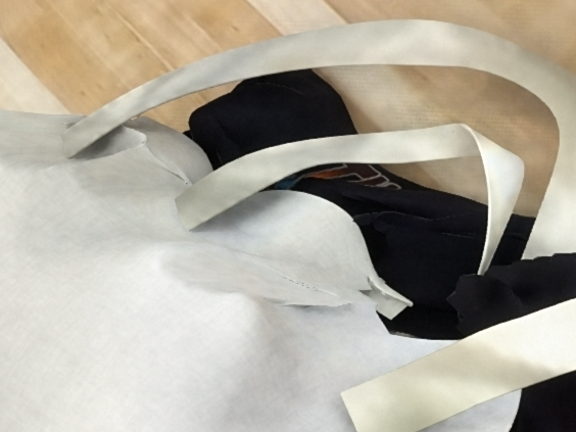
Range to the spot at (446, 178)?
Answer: About 115.2 centimeters.
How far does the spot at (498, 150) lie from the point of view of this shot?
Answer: About 109.7 centimeters.
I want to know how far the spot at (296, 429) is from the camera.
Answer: About 99.2 centimeters.
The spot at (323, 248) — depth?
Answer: About 109.3 centimeters.
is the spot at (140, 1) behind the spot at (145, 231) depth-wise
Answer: Yep.
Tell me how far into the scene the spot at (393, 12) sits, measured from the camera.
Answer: About 120.7 centimeters.
